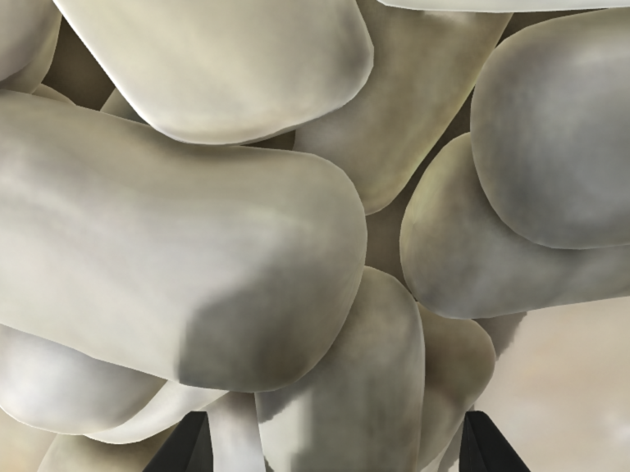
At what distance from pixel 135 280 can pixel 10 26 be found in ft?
0.106

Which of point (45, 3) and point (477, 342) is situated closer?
point (45, 3)

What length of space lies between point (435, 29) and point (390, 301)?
3.9 centimetres

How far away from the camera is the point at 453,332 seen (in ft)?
0.476

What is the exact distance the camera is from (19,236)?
93mm

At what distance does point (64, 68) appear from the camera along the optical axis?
0.438 feet

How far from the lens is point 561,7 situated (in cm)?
8.1

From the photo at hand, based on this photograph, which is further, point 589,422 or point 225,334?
point 589,422

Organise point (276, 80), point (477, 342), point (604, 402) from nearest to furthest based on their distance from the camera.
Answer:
1. point (276, 80)
2. point (477, 342)
3. point (604, 402)

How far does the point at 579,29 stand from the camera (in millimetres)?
88

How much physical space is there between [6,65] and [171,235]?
0.103ft

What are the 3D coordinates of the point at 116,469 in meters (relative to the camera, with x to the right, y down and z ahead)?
(-0.038, 0.045, 0.157)

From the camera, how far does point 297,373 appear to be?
0.312 ft

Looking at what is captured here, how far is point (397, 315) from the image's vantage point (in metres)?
0.116

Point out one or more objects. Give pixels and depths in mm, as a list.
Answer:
- dough roll (141,216): 87 mm

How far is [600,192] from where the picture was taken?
3.48 inches

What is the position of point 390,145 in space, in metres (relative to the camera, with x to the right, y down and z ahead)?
(0.011, -0.013, 0.113)
